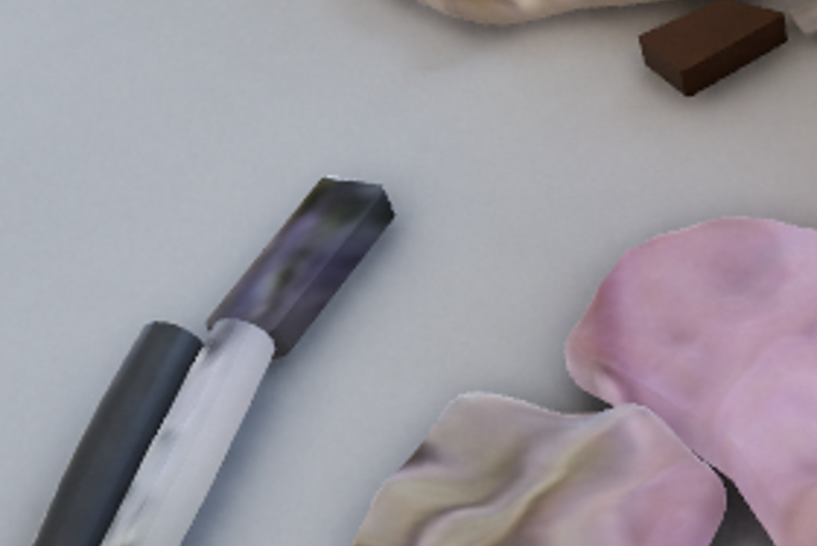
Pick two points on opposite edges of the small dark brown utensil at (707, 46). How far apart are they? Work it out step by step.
True size ≈ 4.9 cm
Opposite edges: (654, 70), (784, 12)
Size in the image = √((784 - 654)² + (70 - 12)²) = 142 px
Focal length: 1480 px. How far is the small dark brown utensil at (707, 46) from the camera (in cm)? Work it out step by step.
Depth = focal length × true size / size in the image = 1480 × 4.9 / 142 = 51.1 cm
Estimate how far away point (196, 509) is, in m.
0.411
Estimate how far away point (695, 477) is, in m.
0.373
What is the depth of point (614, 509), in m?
0.371
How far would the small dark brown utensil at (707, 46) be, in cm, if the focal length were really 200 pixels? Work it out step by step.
Depth = focal length × true size / size in the image = 200 × 4.9 / 142 = 6.9 cm
